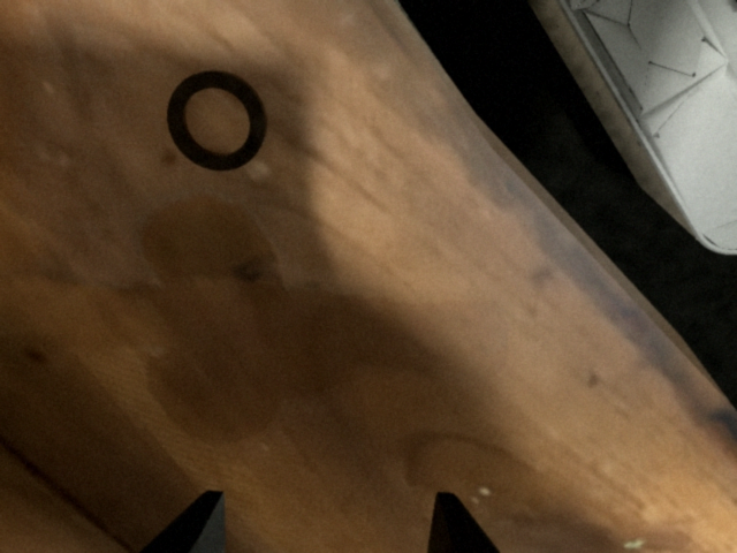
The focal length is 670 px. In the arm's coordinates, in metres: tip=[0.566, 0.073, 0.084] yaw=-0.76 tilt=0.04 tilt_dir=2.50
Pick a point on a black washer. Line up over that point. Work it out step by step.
Black washer: at (226, 164)
Where the gripper would land: (351, 358)
Offset right in the picture ~ -0.029 m
Offset up in the picture ~ 0.045 m
Picture right, in the arm's axes = (cos(yaw), sin(yaw)) = (cos(-0.76), sin(-0.76)) = (0.725, -0.689)
Picture up, in the arm's axes = (-sin(yaw), cos(yaw)) = (0.689, 0.725)
Move = offset right * picture right + offset up * picture up = -0.029 * (0.725, -0.689) + 0.045 * (0.689, 0.725) = (0.010, 0.053) m
New position = tip + move = (0.566, 0.073) + (0.010, 0.053) = (0.576, 0.126) m
Length of the move = sqrt(0.010**2 + 0.053**2) = 0.054 m
Lined up already (within 0.02 m)? 0.054 >= 0.02, so no
